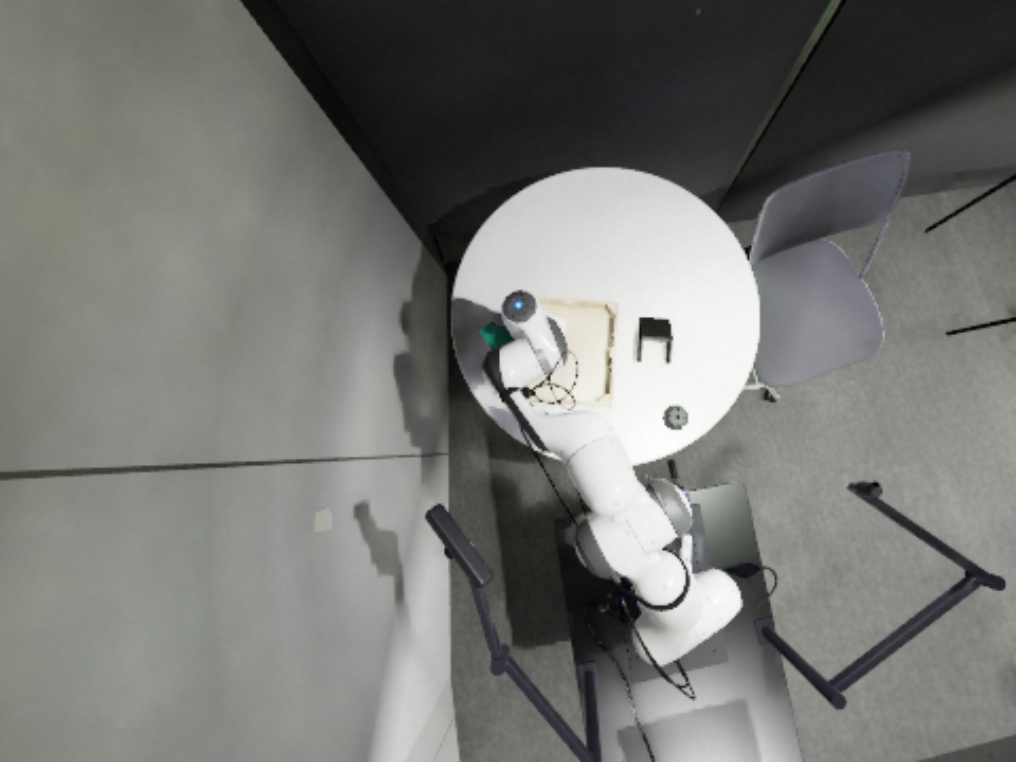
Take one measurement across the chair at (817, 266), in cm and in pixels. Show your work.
Actual size: about 70.8 cm
Edge pixels: (800, 382), (833, 165)
Apparent size = sqrt((833 - 800)^2 + (382 - 165)^2) = 219 px
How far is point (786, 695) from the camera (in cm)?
132.8
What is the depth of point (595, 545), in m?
0.772
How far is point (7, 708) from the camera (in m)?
0.506
